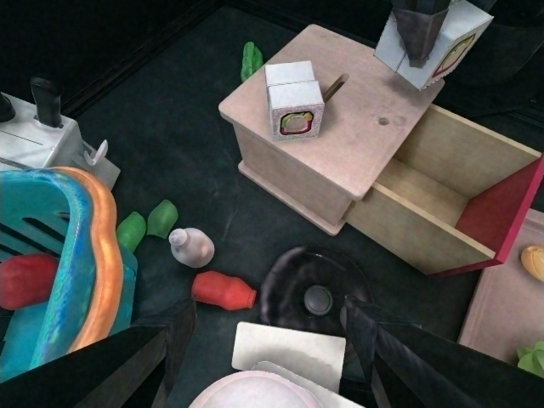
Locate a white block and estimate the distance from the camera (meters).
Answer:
(297, 102), 0.166 meters

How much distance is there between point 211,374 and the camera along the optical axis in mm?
229

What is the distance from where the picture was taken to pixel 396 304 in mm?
245

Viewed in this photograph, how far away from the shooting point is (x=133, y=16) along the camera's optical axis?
0.380 meters

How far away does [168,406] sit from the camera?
0.723ft

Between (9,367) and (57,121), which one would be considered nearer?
(57,121)

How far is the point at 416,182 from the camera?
0.927 feet

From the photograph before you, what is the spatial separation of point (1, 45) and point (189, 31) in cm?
26.3

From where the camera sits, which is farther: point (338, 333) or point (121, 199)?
point (121, 199)

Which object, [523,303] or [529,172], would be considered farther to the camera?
[523,303]

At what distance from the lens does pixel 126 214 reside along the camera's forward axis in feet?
0.985

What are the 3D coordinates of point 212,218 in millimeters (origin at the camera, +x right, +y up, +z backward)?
(-71, -17, -293)

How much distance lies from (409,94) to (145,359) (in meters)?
0.254

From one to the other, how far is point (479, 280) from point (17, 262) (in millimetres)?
448

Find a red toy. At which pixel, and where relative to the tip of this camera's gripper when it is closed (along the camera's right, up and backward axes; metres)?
(223, 289), offset (-0.044, -0.038, -0.126)

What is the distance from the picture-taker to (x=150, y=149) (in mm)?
339

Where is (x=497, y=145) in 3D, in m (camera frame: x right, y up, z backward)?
(0.195, 0.050, -0.211)

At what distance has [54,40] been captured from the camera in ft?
1.055

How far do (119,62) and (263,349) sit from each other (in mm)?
461
